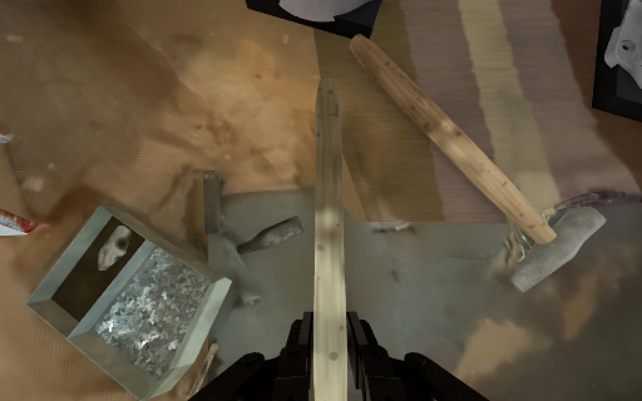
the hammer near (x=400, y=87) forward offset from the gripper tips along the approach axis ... 91 mm
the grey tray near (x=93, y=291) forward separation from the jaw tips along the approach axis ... 74 mm
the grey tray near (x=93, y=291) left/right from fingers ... 237 mm left
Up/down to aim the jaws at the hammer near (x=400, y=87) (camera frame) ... Up
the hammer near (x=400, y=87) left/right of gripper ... Right
